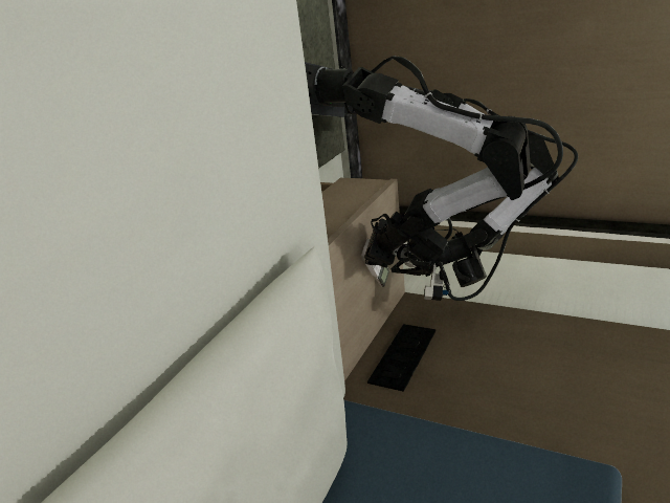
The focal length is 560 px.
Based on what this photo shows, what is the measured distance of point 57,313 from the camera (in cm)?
53.3

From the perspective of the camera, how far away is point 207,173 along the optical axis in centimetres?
70.8

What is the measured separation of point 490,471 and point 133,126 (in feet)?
2.793

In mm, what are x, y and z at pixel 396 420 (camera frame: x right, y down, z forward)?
(128, 354, 1163)

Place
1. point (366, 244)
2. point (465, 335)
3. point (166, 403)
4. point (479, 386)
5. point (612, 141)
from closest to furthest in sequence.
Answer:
point (166, 403)
point (479, 386)
point (366, 244)
point (465, 335)
point (612, 141)

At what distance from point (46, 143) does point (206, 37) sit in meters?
0.262

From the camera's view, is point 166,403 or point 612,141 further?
point 612,141

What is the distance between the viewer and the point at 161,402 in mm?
614

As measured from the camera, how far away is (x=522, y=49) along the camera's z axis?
1.694 metres

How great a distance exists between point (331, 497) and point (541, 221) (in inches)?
48.53

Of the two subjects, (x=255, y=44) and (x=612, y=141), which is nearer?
(x=255, y=44)

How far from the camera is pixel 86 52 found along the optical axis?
0.532 meters

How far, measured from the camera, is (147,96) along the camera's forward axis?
0.605m

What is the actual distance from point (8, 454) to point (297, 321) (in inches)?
14.96

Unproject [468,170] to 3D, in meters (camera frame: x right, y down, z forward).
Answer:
(0.467, -0.284, 1.942)

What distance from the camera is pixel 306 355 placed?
2.584 ft

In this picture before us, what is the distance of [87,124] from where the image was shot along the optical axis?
0.541 m
